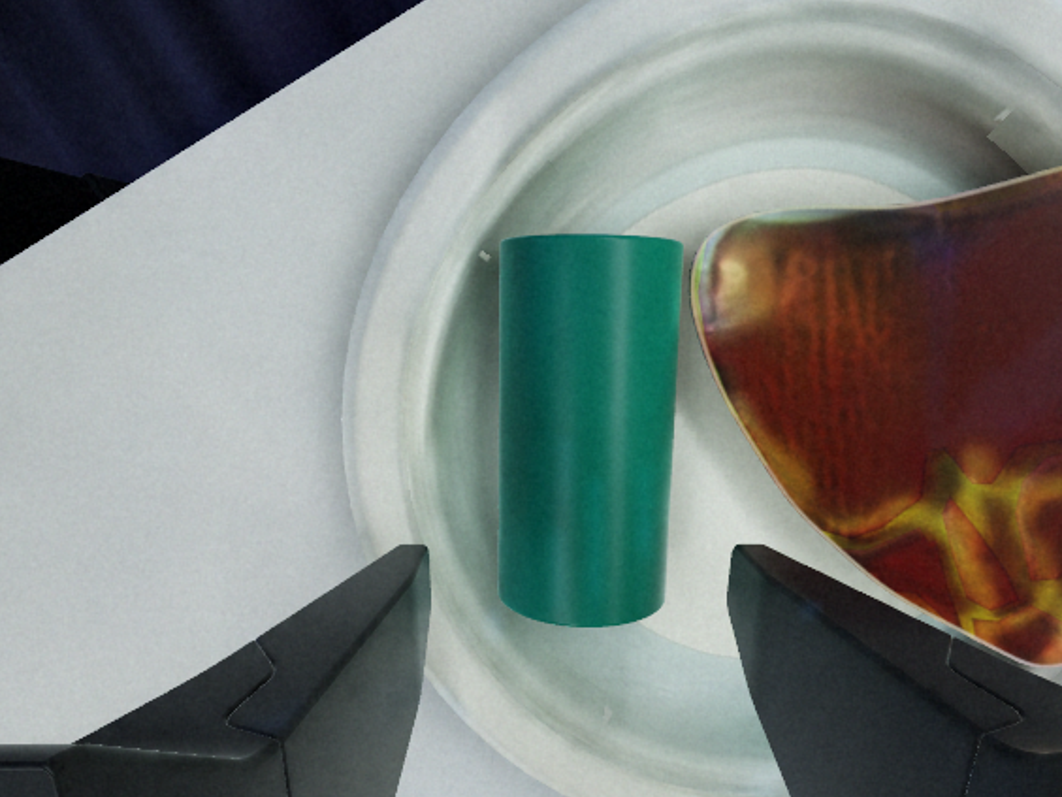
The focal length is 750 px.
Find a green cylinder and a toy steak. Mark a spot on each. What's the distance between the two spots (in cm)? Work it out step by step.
Green cylinder: at (556, 311), depth ≈ 11.0 cm
Toy steak: at (944, 460), depth ≈ 12.2 cm
Offset across the image ≈ 6.7 cm
Depth offset = 12.2 - 11.0 = 1.2 cm
Straight-line distance = √(offset across the image² + depth offset²) = √(6.7² + 1.2²) = 6.8 cm
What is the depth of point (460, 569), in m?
0.135
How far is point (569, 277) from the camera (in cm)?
10.8
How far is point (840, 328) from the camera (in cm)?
12.1
